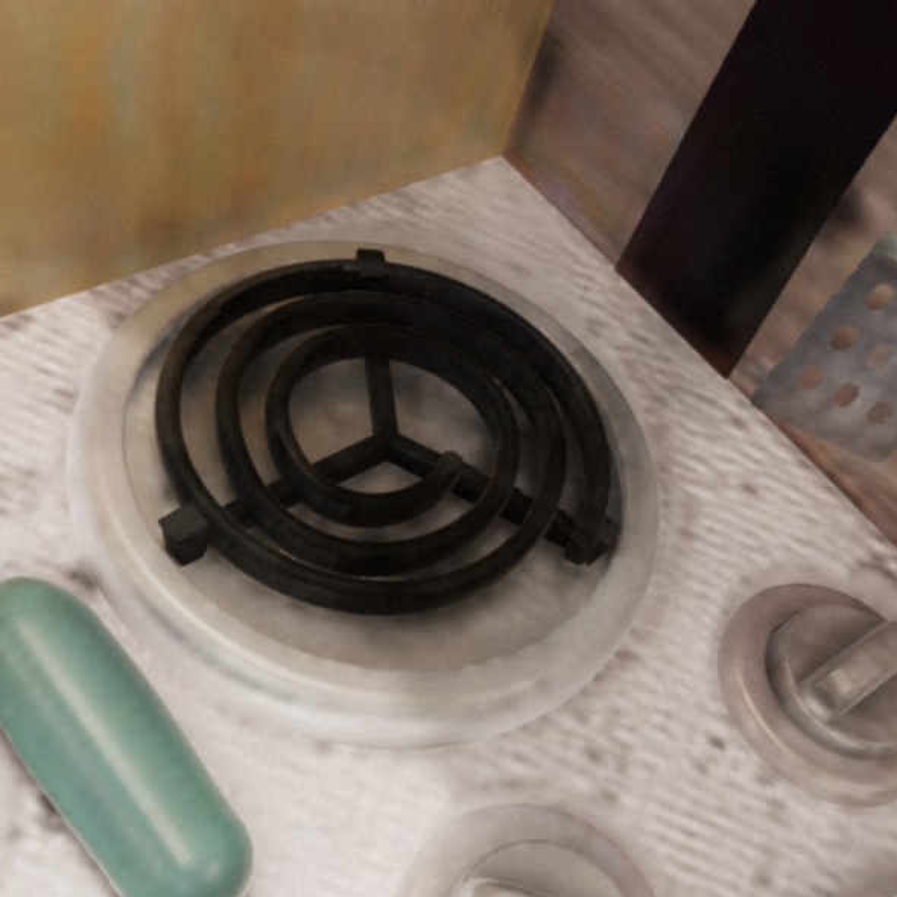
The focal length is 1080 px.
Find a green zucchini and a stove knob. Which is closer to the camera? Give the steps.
Green zucchini: at (96, 771), depth ≈ 17.4 cm
Stove knob: at (839, 704), depth ≈ 22.6 cm
Compare the depths: 17.4 < 22.6
Closer to the camera: green zucchini
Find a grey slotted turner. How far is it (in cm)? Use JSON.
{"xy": [847, 432], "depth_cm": 21.4}
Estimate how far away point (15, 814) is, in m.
0.189
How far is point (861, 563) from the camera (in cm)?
27.5
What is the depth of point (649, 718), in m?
0.233
